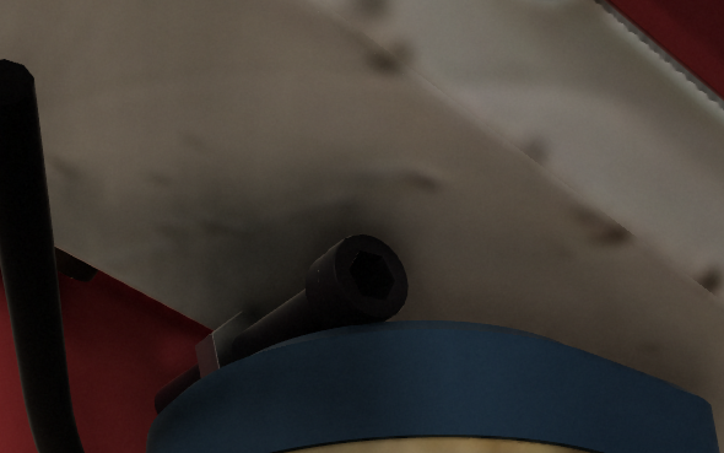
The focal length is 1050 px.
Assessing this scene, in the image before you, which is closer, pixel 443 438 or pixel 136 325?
pixel 443 438

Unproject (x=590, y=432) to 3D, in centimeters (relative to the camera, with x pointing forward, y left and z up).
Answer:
(10.5, -2.3, -2.1)

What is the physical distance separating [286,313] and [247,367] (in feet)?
0.041

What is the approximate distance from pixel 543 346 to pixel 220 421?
1.34 inches

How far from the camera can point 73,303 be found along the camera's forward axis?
0.162 metres

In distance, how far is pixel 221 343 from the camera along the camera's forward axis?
0.427 feet

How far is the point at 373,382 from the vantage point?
10.3cm

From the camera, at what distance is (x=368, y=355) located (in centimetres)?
10.5

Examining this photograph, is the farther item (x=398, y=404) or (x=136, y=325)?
(x=136, y=325)

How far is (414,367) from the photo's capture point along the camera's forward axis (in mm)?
104

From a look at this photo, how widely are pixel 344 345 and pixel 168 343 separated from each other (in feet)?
0.225

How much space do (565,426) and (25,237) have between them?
0.054 metres

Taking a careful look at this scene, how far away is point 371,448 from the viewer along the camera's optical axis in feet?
0.328

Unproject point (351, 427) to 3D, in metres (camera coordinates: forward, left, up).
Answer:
(0.101, 0.001, -0.019)

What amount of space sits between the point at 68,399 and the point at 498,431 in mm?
47

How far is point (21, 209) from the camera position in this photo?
0.088 metres

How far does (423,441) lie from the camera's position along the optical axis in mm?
100

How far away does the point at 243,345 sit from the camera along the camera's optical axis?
128 mm

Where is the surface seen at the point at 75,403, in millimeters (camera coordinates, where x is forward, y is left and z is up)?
(167, 44, -27)

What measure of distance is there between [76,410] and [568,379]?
9.0cm
